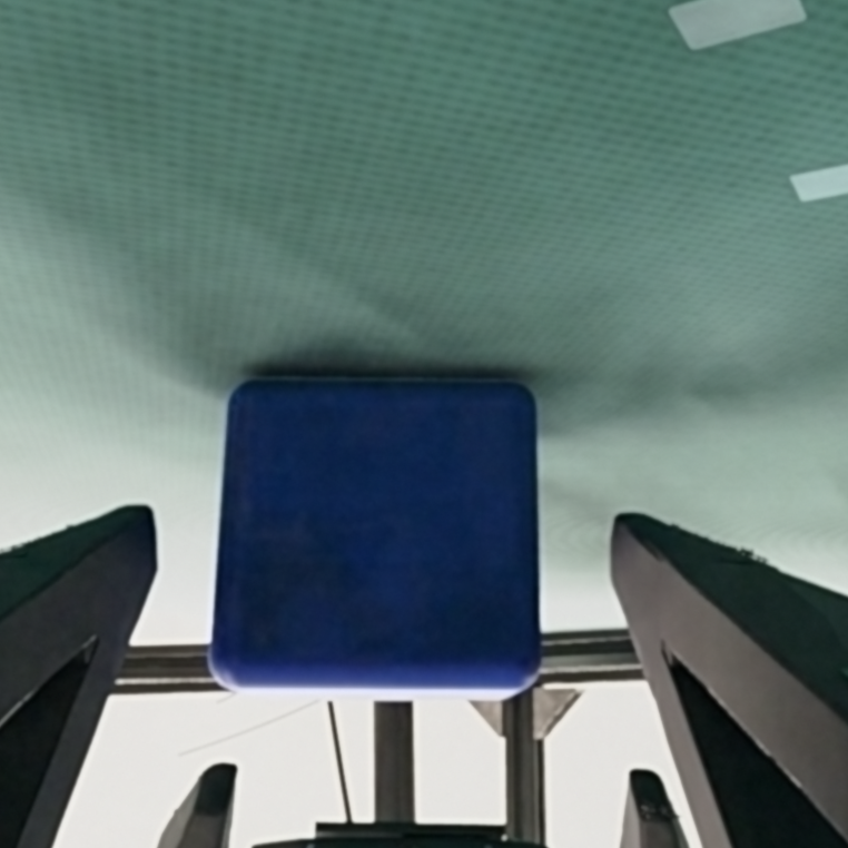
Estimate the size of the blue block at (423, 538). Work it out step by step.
Real size ≈ 4.0 cm
Endpoints: (217, 538), (539, 538)
Size in pixels = 539 - 217 = 322 px
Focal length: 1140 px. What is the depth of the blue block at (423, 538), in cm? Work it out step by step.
Distance from the camera = focal length · real size / size in pixels = 1140 · 4.0 / 322 = 14.2 cm
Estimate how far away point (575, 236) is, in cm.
10.9
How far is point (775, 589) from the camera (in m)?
0.12
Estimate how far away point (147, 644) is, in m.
0.63
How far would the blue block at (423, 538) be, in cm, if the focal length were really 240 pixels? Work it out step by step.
Distance from the camera = focal length · real size / size in pixels = 240 · 4.0 / 322 = 3.0 cm
